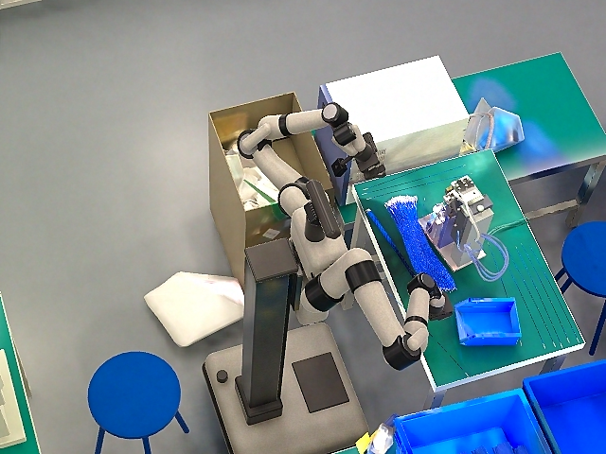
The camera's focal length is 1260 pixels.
**Is the camera closer to the spot at column 63, row 365 than to the blue plastic bin seen at column 503, row 327? Return a boolean.**
False

**From where the camera stands, is the spot at column 311, row 88 or the blue wires seen at column 395, row 218 closer?**
The blue wires seen at column 395, row 218.

**the depth at the grey press machine seen at column 461, row 225 (m)?**
Approximately 3.79 m.

